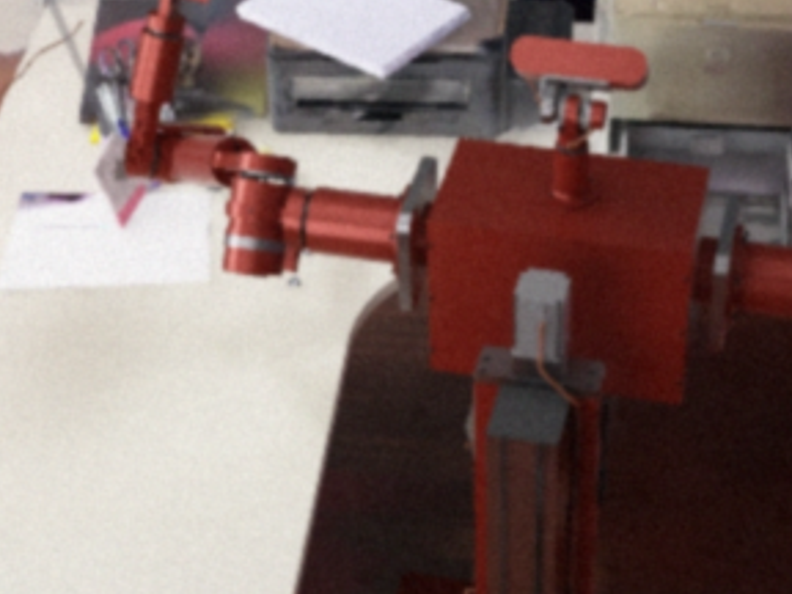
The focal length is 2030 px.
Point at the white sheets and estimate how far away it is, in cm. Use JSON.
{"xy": [45, 226], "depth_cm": 304.8}
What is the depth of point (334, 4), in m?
3.218
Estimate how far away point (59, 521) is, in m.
2.562
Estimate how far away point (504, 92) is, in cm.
319.5
